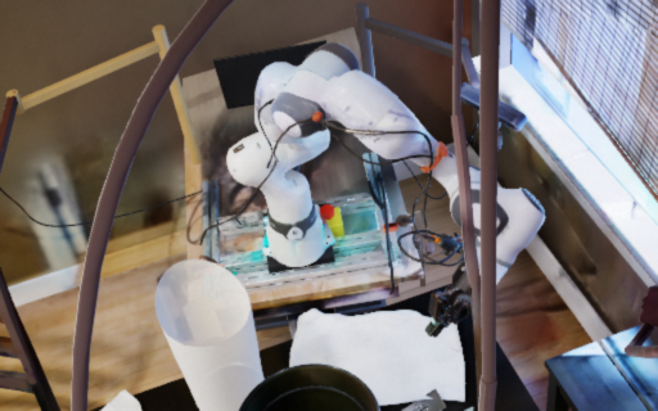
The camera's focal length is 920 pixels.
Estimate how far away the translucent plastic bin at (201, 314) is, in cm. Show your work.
Actual size ≈ 18.9 cm
Edge pixels: (172, 352), (253, 316)
Size in pixels = √((253 − 172)² + (352 − 316)²) = 89 px
Depth = focal length × actual size ÷ size in pixels = 920 × 18.9 ÷ 89 = 195.4 cm
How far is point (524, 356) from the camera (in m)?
3.013
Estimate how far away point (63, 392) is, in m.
3.131
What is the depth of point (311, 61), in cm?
182.5
